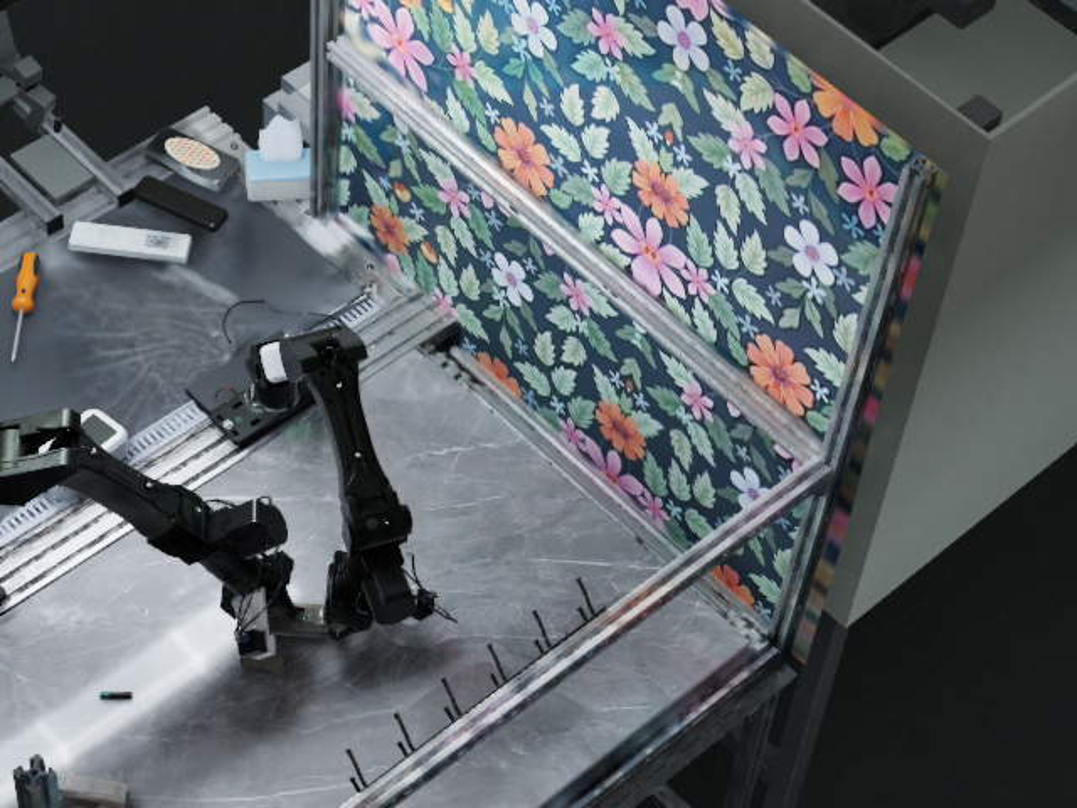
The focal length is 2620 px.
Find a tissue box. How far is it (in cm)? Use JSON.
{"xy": [288, 175], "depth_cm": 412.4}
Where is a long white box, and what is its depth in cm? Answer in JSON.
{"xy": [164, 251], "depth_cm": 405.6}
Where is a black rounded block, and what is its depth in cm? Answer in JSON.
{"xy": [197, 206], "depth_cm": 412.3}
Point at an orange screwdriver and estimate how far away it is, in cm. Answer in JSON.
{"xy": [29, 266], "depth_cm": 399.5}
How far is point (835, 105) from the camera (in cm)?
308.5
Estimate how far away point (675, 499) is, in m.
3.822
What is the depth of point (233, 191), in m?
4.171
